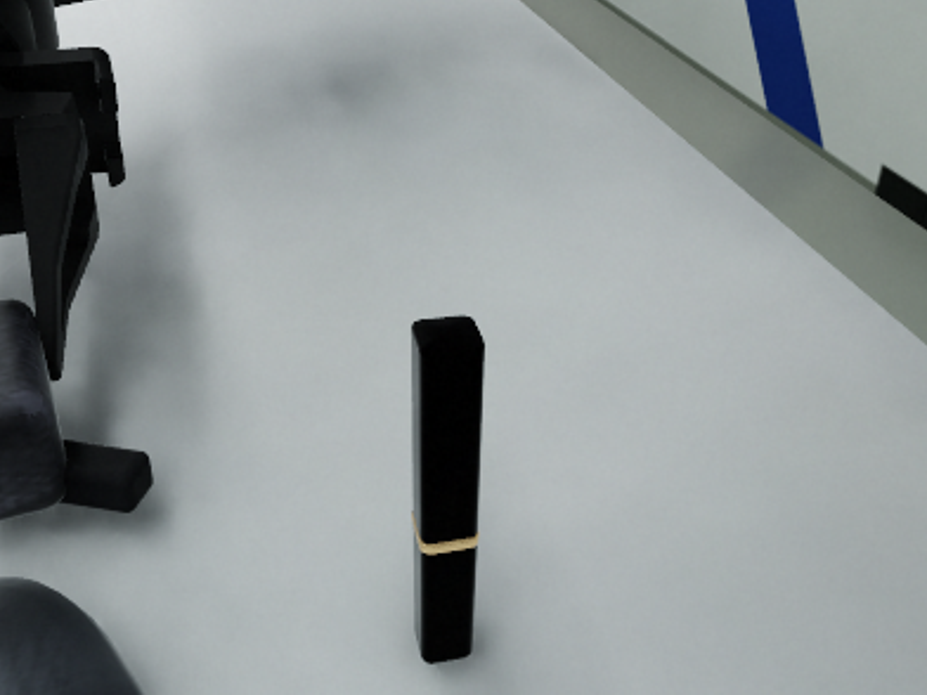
Kindly provide the distance between the black power adapter at (3,469) and the black lipstick tube at (438,388).
[a] 5.4 inches [b] 3.7 inches
Answer:
a
What's the actual width across the black lipstick tube at (438,388)?
[a] 1.1 inches [b] 0.6 inches
Answer:
b
I want to know how far the black power adapter at (3,469) is from the camera.
[a] 39.4 inches [b] 20.9 inches [c] 11.0 inches
Answer:
c
I want to know how far the black lipstick tube at (438,388) is from the camera.
[a] 4.8 inches [b] 8.7 inches [c] 28.6 inches [d] 15.8 inches
Answer:
b
